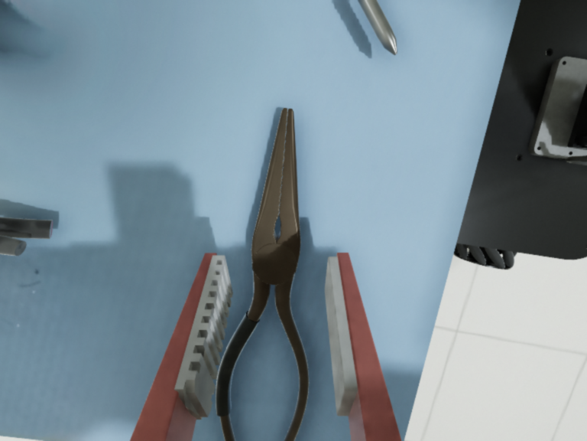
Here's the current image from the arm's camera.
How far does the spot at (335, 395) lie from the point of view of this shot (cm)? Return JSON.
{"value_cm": 7.9}
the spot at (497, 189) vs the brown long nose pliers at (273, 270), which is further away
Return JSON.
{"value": "spot at (497, 189)"}
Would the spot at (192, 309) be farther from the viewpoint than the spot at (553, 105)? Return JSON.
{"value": false}
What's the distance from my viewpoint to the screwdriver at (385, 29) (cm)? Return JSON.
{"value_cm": 9.7}
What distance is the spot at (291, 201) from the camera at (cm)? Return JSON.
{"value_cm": 11.4}
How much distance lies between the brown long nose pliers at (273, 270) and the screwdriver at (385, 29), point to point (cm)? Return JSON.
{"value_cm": 9.4}
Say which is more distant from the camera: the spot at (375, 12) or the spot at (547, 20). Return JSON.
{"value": "spot at (547, 20)"}
